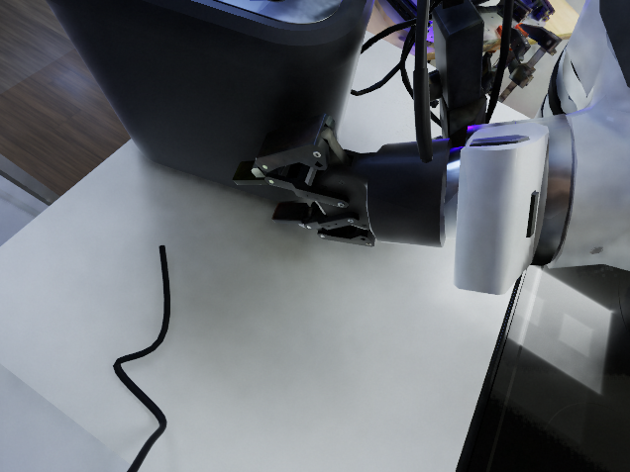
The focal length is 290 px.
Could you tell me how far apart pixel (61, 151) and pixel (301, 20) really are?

164.7 cm.

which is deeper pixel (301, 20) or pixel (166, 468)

Pixel (166, 468).

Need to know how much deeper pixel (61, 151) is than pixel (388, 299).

100.7 cm.

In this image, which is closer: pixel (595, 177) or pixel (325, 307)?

Pixel (595, 177).

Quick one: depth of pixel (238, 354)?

27.4 cm.

